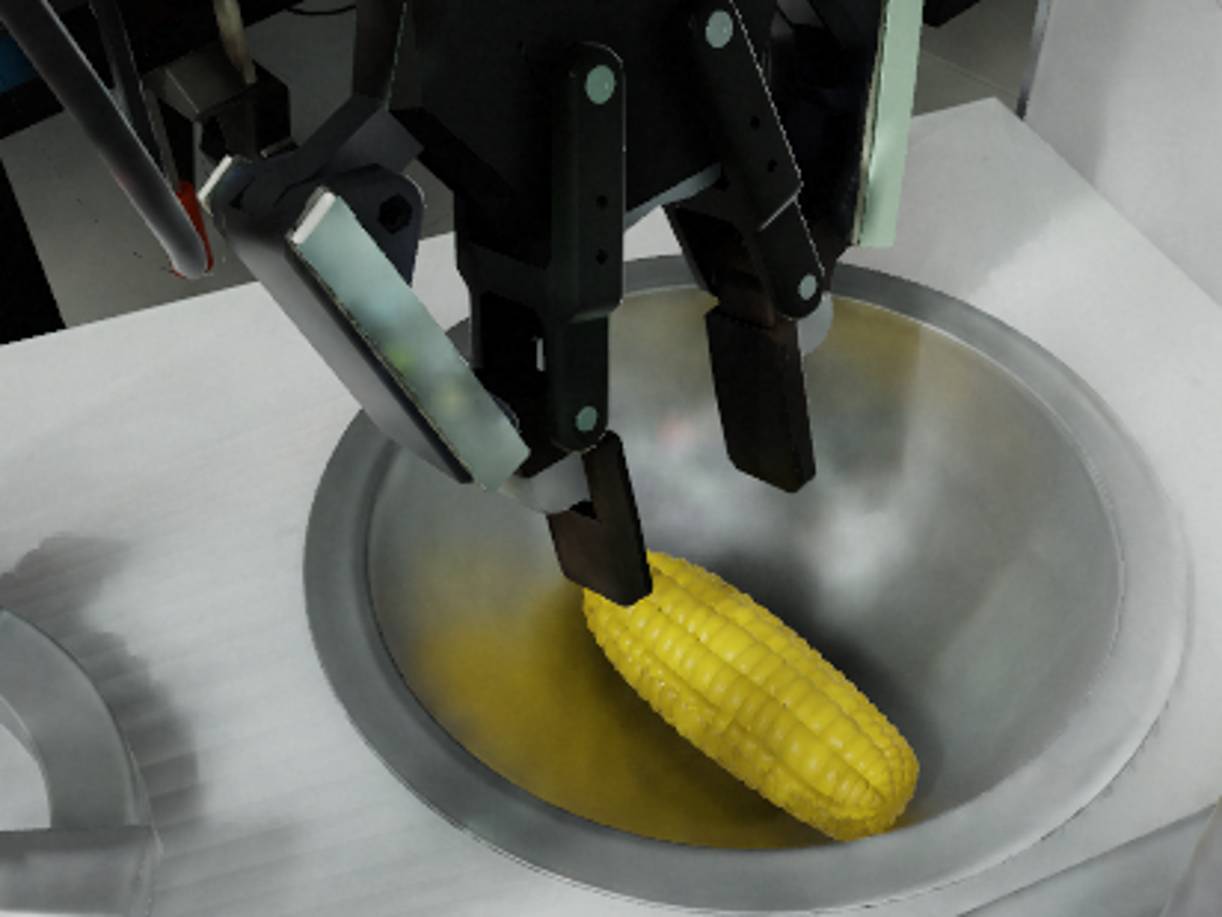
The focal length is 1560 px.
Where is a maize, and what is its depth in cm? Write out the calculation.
Position in the image: (719, 684)
Endpoints: (701, 750), (797, 638)
Size in pixels = sqrt((797 - 701)^2 + (750 - 638)^2) = 148 px
Physical size ≈ 3.1 cm
Depth = focal length * physical size / size in pixels = 1560 * 3.1 / 148 = 32.7 cm
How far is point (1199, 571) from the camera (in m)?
0.293
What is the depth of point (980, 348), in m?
0.330
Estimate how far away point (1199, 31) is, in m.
0.326
